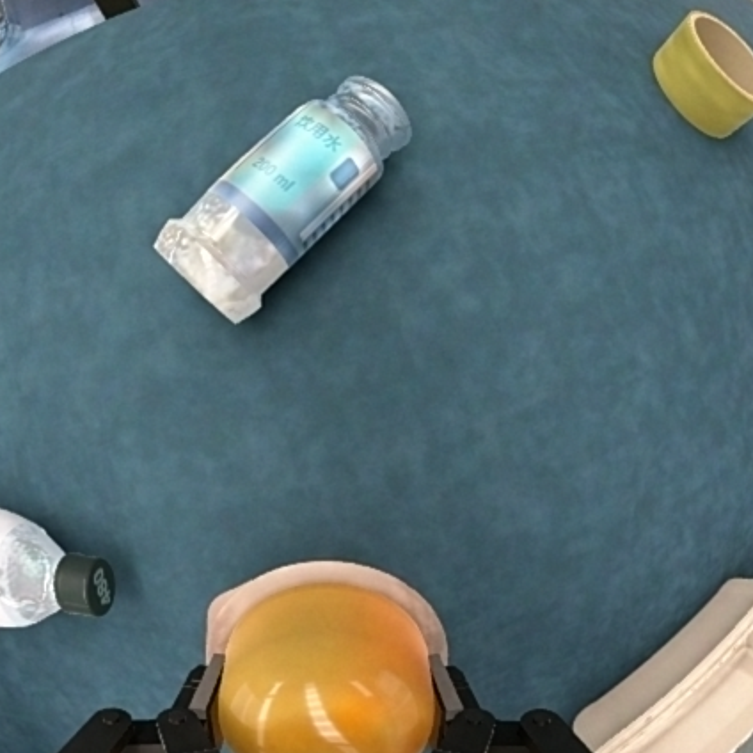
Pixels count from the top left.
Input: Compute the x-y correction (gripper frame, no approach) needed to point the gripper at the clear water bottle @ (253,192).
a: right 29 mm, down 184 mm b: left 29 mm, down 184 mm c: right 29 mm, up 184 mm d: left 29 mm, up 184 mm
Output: d: left 29 mm, up 184 mm
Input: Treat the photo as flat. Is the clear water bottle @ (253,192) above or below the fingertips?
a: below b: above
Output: b: above
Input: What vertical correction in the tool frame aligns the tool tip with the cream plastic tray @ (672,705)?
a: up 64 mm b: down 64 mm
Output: b: down 64 mm
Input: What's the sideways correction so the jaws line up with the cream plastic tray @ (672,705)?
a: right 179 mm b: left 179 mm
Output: a: right 179 mm
